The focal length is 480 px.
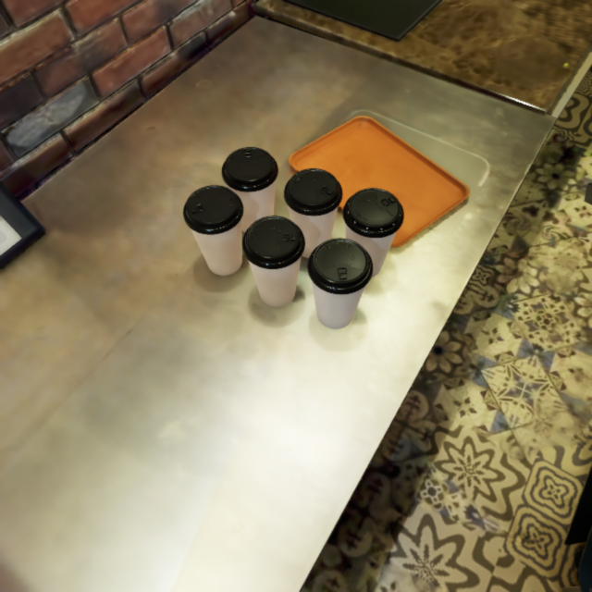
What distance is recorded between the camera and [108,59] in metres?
1.05

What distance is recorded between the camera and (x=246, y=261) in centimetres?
85.1

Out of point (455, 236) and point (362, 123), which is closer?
point (455, 236)

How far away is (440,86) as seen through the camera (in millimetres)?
1109

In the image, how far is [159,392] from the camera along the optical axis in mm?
723

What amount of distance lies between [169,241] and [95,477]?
1.346 ft

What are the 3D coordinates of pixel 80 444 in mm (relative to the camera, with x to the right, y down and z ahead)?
(-305, 209, 683)

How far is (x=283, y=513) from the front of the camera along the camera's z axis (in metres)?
0.63

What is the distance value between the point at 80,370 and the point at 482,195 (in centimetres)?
77.4

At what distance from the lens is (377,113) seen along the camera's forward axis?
1.06m

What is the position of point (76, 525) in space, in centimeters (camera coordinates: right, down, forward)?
(-28.4, 29.8, 62.7)

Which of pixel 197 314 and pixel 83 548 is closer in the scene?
pixel 83 548

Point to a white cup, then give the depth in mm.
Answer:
(278, 280), 721 mm

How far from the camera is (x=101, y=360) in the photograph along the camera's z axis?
0.75 metres

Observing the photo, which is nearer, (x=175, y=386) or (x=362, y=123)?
(x=175, y=386)

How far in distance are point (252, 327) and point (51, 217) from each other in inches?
17.95

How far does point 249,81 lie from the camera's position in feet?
3.70

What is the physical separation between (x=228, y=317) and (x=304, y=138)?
0.45m
